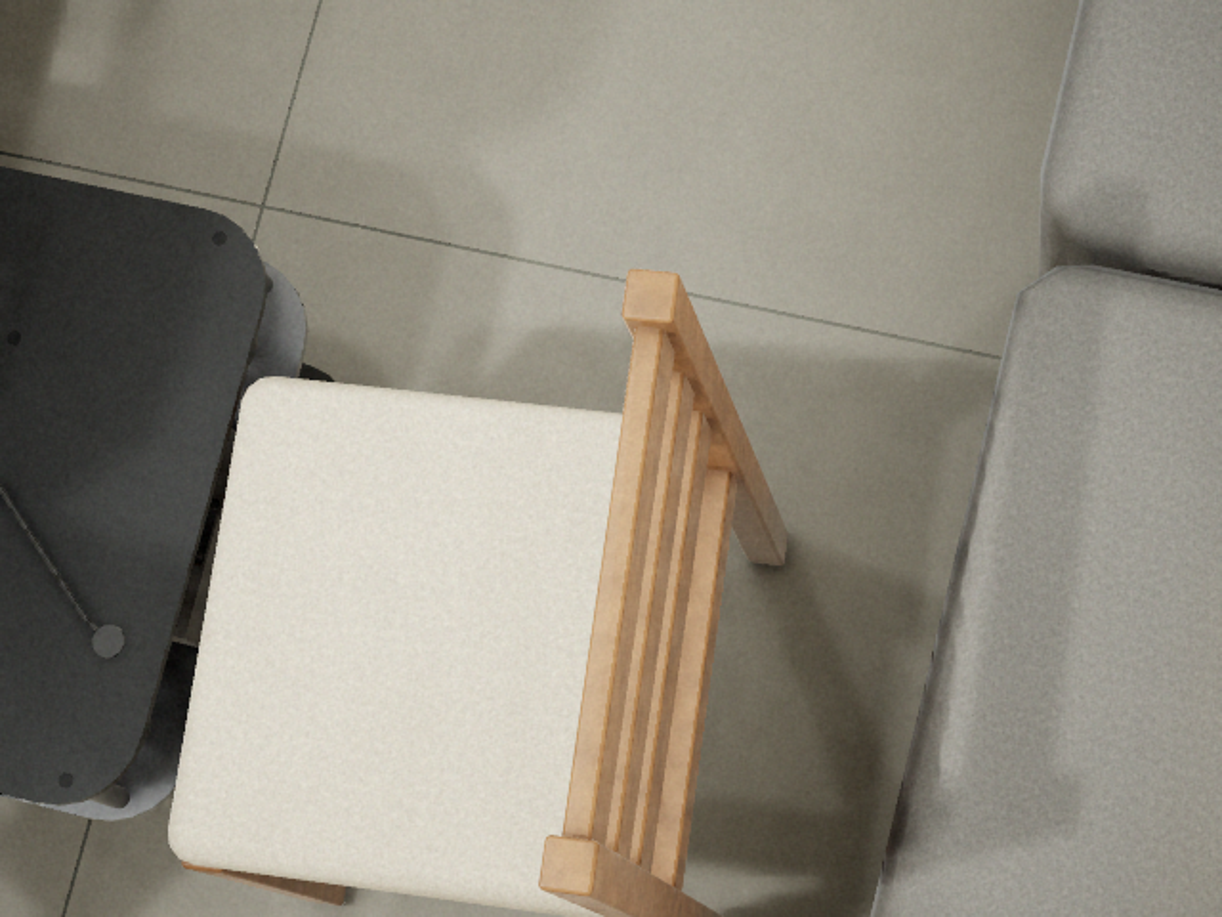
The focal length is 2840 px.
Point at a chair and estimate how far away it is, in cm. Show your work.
Position in the image: (497, 721)
Endpoints: (217, 540), (717, 625)
Size in the image = √((717 - 217)² + (625 - 540)²) = 507 px
Real size ≈ 41.7 cm
Distance from the camera = focal length · real size / size in the image = 2840 · 41.7 / 507 = 233.6 cm
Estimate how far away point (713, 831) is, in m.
2.712
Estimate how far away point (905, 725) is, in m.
2.708
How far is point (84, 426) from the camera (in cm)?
245.5
